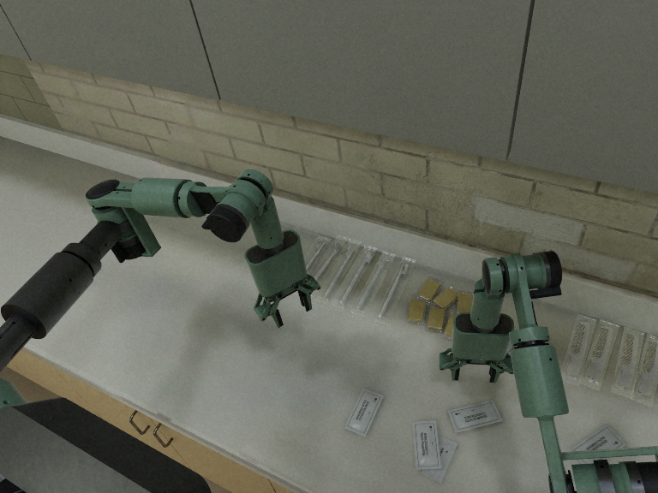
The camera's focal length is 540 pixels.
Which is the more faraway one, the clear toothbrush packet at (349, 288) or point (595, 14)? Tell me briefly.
The more distant is the clear toothbrush packet at (349, 288).
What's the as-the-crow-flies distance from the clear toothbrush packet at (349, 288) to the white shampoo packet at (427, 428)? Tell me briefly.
They're about 37.8 centimeters apart.
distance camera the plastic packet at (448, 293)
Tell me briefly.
126.0 centimeters from the camera.
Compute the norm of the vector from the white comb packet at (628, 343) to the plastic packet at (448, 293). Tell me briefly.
It comes to 38.0 centimeters.
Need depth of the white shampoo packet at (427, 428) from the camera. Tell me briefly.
The white shampoo packet at (427, 428) sits about 105.4 centimeters away.
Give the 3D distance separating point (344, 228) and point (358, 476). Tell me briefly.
Around 60.2 centimeters.
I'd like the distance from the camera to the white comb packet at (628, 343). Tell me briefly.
112.6 centimeters or so.
